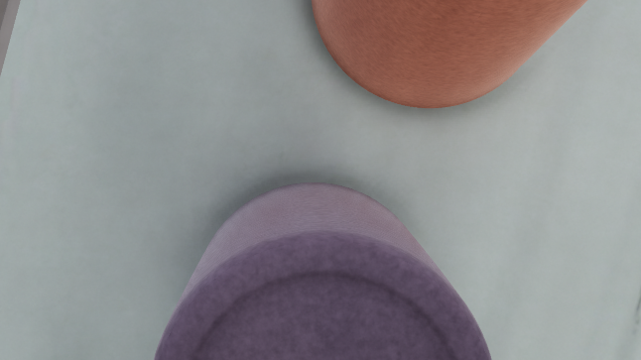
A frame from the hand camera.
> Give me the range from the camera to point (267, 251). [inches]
That's 4.3 inches.
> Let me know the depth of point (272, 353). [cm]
Point (272, 353) sits about 10.9 centimetres away.
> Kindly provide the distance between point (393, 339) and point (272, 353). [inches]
They're about 0.8 inches apart.
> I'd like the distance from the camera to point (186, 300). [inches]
Its depth is about 4.4 inches.
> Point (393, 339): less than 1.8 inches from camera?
No
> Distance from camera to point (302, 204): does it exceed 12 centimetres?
Yes
